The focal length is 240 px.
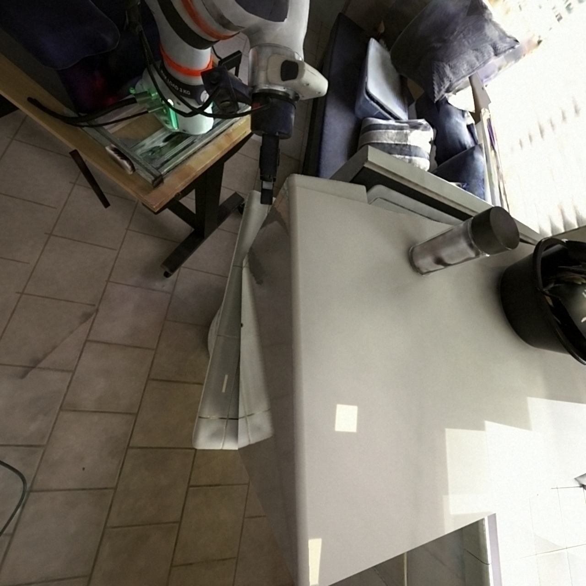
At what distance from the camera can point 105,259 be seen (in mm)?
1238

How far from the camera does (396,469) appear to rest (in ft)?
0.734

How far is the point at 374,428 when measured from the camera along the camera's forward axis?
0.738 feet

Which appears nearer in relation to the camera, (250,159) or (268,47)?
(268,47)

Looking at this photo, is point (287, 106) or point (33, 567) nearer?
point (287, 106)

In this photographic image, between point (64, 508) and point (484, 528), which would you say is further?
point (64, 508)

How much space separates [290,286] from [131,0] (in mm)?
283

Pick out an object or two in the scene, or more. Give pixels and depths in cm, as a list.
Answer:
- black bowl (547,252): 35.4 cm
- pepper shaker (447,246): 24.8 cm

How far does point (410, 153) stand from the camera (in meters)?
1.328

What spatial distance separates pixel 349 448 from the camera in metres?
0.212

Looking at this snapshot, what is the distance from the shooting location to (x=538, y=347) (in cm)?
33.3

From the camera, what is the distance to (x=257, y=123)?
0.389m

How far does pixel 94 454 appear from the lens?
106.1 centimetres

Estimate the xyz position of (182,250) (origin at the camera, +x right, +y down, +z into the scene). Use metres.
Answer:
(-0.592, -0.230, 1.276)

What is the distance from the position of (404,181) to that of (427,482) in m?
0.359

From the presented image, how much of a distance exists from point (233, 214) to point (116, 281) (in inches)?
30.38

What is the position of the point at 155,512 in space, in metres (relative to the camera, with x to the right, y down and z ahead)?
(-0.634, 1.009, 1.093)

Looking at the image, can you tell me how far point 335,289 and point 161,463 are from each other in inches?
54.77
